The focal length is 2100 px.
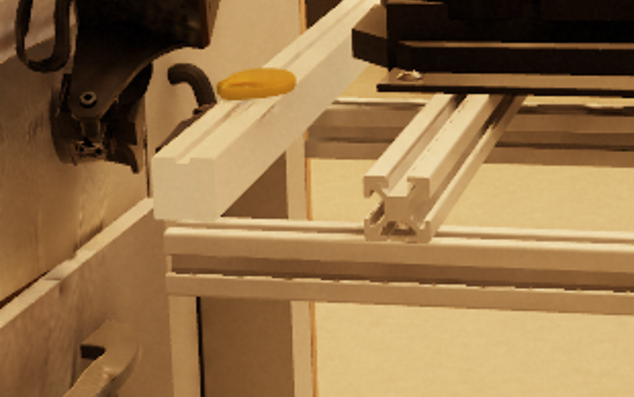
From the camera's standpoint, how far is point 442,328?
96.84 inches

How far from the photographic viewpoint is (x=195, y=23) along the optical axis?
712mm

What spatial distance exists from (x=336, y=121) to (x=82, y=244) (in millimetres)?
115

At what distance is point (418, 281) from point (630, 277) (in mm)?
63

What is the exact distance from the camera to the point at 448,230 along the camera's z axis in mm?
628

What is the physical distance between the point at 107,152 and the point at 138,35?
0.139 ft

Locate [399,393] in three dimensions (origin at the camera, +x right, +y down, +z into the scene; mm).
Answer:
(89, 210, 2256)

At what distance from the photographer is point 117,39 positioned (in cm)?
72.3

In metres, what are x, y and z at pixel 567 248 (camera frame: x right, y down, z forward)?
(0.073, 0.015, 0.606)

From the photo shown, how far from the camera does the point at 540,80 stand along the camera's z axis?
718 mm

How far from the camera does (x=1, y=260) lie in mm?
746

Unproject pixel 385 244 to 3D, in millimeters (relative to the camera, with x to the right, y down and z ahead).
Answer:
(20, 14, 619)

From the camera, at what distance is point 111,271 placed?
2.738 ft

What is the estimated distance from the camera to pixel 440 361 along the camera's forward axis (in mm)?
2351

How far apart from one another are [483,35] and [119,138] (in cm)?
13.2

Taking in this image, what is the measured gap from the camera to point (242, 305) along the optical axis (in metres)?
1.04
